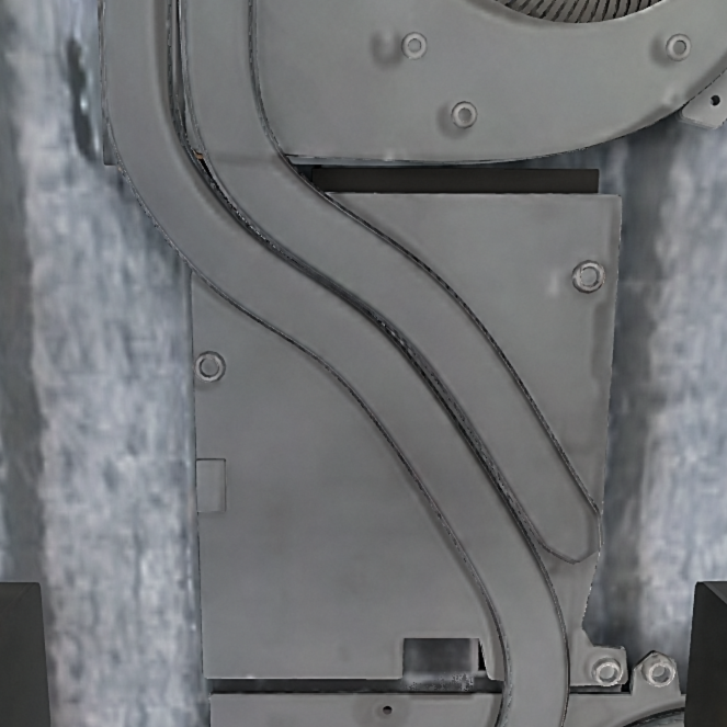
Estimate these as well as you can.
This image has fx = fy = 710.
(1) How far left or right should I steer the arm to line up with the surface at (x=329, y=76)?
Solution: Estimate: 5 mm to the left.
(2) How far left or right should I steer the arm to line up with the surface at (x=716, y=64)?
Solution: Estimate: 52 mm to the right.
(3) In the eye-in-hand camera, how far vertically is the surface at (x=716, y=64) from the gripper's approach line?
Solution: About 81 mm up.
(4) How far past the fingertips, in the pointing direction, is the surface at (x=363, y=148)?
Solution: 10 mm or so.
(5) How far does the arm still need to advance before the fingertips are even with the surface at (x=329, y=76)?
Solution: Around 10 mm forward.
